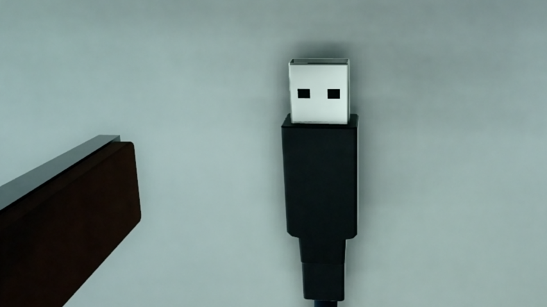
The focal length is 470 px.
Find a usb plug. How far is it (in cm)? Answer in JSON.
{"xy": [308, 181], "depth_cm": 9.8}
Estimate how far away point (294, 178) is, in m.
0.098
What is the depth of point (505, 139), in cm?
10.4
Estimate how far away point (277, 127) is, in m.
0.105
